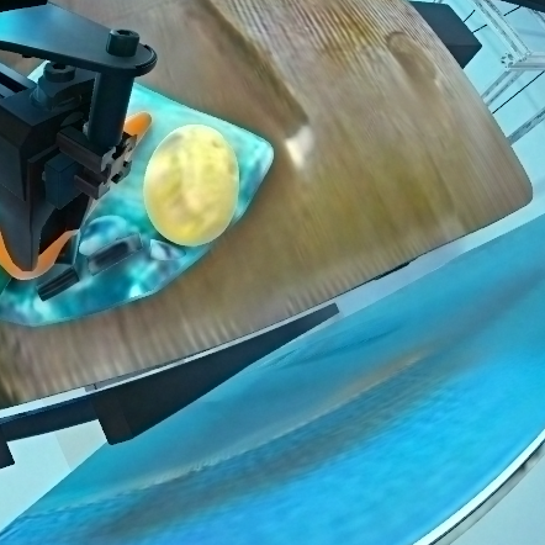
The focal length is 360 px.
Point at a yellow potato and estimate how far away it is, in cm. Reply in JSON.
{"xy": [201, 197], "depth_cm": 12.4}
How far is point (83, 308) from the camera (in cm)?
11.8
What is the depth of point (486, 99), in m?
0.449
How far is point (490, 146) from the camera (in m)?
0.240
